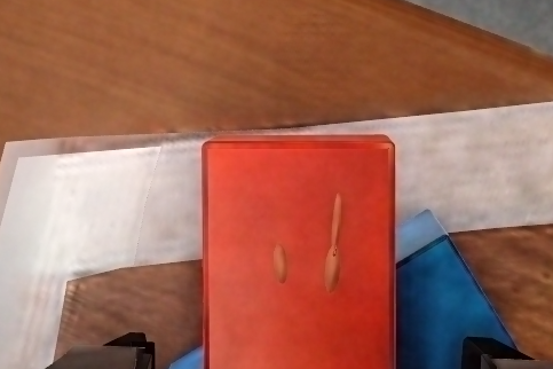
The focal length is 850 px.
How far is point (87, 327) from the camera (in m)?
0.17
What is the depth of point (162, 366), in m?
0.17
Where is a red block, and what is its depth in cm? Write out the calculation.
Location: (317, 248)
Opposite edges: (202, 280), (396, 280)
Apparent size = 396 - 202 = 194 px
True size ~ 2.8 cm
Depth = focal length * true size / apparent size = 850 * 2.8 / 194 = 12.3 cm
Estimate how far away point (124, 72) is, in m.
0.17
